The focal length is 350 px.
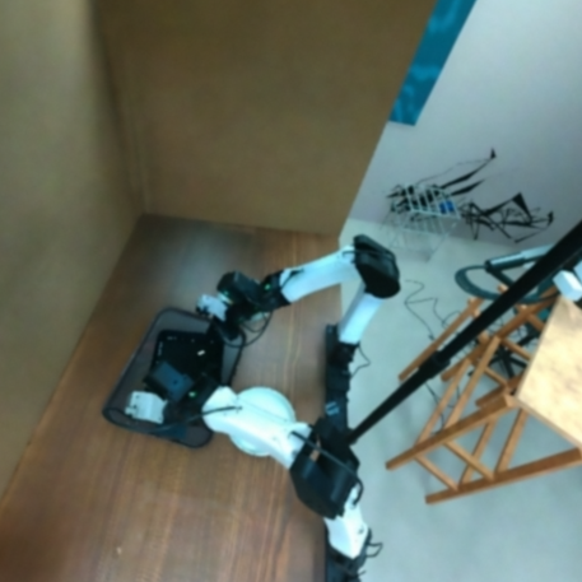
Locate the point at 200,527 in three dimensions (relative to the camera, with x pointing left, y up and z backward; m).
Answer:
(0.208, -0.545, -0.714)

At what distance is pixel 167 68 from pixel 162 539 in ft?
4.047

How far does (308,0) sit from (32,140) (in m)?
0.760

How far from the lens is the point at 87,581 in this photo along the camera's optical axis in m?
0.603

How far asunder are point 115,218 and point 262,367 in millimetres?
685

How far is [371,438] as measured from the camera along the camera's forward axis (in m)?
1.727

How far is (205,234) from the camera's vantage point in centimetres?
135.6

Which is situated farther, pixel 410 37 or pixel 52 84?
pixel 410 37

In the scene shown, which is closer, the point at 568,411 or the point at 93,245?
the point at 93,245

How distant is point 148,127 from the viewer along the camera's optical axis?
1147 millimetres

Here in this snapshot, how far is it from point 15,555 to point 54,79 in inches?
39.02

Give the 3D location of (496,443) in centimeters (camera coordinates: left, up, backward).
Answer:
(-107.5, -83.1, -187.4)

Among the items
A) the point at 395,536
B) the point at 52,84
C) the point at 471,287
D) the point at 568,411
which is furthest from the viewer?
the point at 395,536

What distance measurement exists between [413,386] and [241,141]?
965 millimetres

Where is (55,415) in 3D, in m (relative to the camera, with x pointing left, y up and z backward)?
(0.604, -0.322, -0.796)

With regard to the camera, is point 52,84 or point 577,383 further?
point 577,383

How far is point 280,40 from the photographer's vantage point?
3.387ft

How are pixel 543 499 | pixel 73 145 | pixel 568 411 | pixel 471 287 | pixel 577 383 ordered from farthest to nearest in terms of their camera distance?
1. pixel 543 499
2. pixel 471 287
3. pixel 577 383
4. pixel 568 411
5. pixel 73 145

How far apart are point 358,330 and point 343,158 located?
2.203ft

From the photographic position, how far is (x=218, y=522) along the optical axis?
2.394 ft

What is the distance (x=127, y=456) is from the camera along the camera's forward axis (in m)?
0.775

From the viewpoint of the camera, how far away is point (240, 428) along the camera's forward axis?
0.507 meters

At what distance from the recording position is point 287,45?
1042 millimetres
